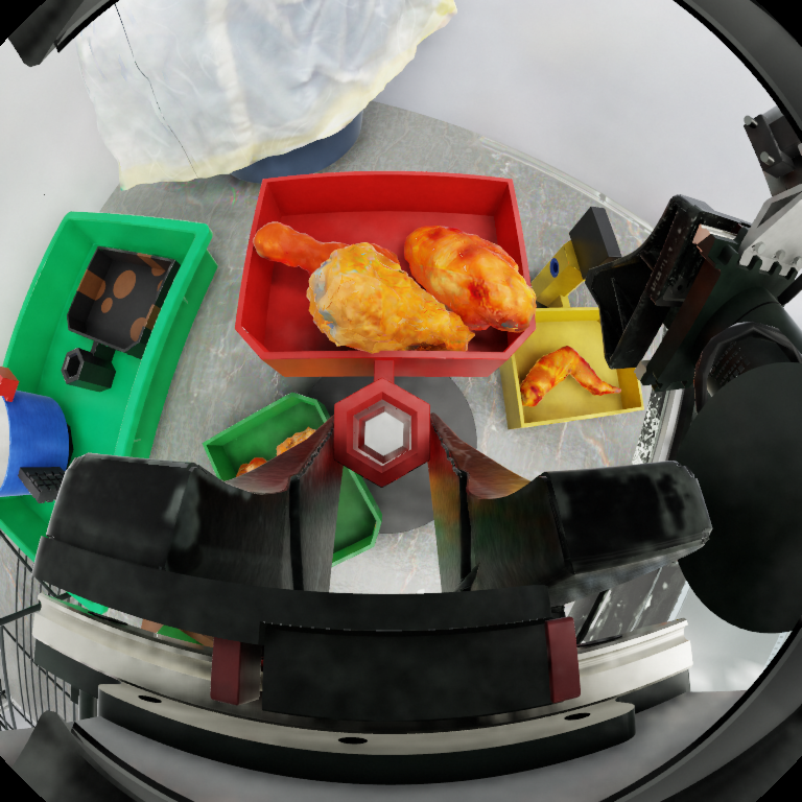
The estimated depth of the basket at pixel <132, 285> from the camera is 31.1 centimetres.
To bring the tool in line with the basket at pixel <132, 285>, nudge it left.
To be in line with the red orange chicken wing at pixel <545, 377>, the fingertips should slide 12.9 centimetres right.
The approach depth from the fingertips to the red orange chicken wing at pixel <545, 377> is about 10.8 centimetres.
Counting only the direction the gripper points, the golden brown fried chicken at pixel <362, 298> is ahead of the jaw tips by 2.2 centimetres.
